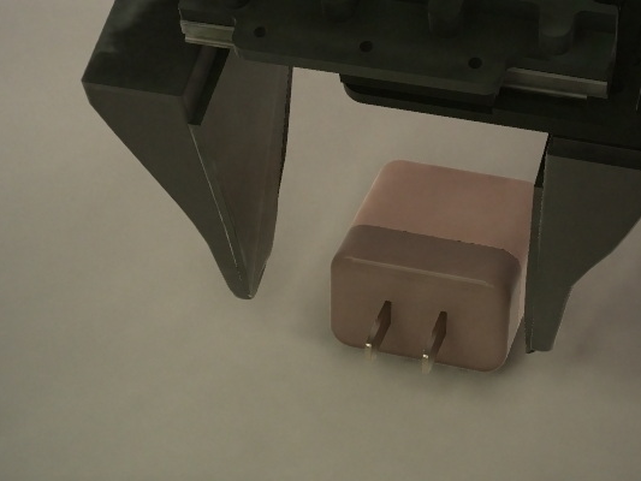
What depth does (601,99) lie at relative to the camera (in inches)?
13.97

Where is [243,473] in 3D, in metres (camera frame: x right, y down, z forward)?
(-0.016, 0.049, 0.417)

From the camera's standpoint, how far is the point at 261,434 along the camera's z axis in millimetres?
428

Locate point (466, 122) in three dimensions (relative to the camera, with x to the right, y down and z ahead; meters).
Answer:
(0.039, -0.032, 0.535)

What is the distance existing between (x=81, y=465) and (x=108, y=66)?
8.9cm

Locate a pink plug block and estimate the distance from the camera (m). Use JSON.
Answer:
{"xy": [419, 242], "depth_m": 0.441}

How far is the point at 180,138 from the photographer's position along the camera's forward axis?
39.1 centimetres

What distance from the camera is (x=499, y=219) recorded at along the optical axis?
0.449 meters

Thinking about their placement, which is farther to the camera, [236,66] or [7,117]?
[7,117]

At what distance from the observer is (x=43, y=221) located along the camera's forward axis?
494mm

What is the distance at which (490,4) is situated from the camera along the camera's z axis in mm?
354

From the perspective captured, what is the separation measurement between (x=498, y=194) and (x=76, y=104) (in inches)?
5.48

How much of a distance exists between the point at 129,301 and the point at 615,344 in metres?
0.113

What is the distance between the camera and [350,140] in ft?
1.730

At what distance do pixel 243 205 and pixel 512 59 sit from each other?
0.286ft

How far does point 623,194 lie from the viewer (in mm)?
365

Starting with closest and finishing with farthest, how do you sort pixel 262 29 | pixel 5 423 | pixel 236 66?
pixel 262 29 < pixel 236 66 < pixel 5 423

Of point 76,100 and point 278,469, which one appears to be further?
point 76,100
